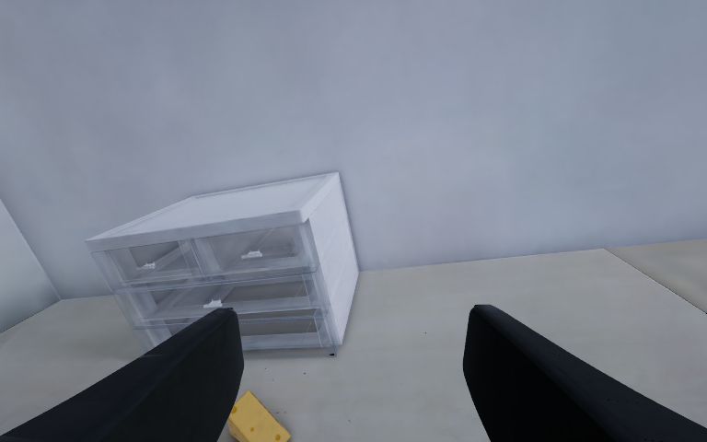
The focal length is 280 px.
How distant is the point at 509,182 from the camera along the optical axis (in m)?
0.55

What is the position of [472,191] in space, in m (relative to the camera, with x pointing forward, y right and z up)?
(0.562, 0.235, 0.059)

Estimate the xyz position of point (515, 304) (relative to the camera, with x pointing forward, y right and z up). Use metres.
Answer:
(0.464, 0.263, -0.136)

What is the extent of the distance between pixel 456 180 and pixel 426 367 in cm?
34.5

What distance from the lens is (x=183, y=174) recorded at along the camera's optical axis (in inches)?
25.16

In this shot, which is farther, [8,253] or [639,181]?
[8,253]

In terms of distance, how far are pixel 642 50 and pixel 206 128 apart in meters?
0.78

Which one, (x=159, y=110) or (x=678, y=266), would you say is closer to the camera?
(x=678, y=266)

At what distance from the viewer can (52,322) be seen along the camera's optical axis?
712 millimetres

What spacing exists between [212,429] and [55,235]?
40.45 inches

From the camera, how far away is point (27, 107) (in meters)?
0.64

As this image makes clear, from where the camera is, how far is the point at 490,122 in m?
0.52

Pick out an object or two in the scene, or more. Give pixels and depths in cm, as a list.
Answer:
- white drawer box (209, 248): 40.5 cm

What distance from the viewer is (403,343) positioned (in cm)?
43.0

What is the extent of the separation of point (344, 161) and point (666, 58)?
0.54 m

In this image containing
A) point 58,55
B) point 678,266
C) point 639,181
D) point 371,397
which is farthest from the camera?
point 58,55

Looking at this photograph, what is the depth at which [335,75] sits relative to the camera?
523 millimetres

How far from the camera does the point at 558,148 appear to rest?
1.687 feet
